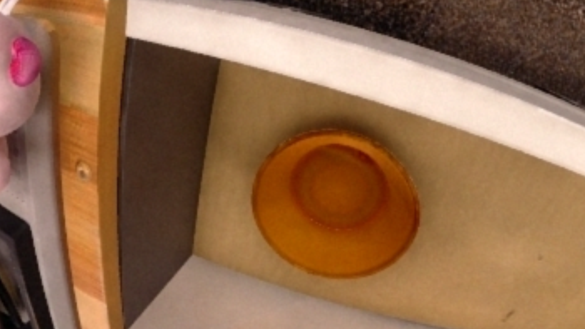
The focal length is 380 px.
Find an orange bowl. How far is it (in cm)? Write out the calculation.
Position in the image: (330, 217)
Edge pixels: (260, 167), (412, 242)
Size in pixels = √((412 − 260)² + (242 − 167)²) = 169 px
Real size ≈ 8.0 cm
Depth = focal length × real size ÷ size in pixels = 380 × 8.0 ÷ 169 = 18.0 cm
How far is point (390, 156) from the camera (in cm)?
15.4
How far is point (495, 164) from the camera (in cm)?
16.6
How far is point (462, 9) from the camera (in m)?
0.514
